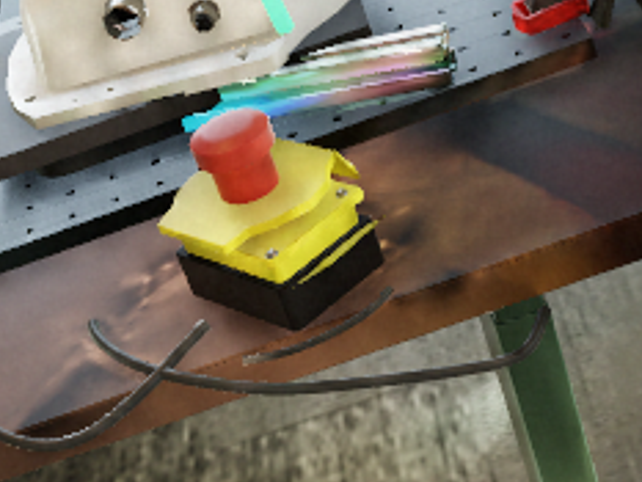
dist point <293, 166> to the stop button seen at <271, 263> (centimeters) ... 5.9
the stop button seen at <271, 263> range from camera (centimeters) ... 81.2
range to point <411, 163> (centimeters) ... 92.6
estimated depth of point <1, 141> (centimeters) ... 100.2
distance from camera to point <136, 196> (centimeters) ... 96.1
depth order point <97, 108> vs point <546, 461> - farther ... point <546, 461>
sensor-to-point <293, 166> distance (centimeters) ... 84.9
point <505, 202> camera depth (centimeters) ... 87.1
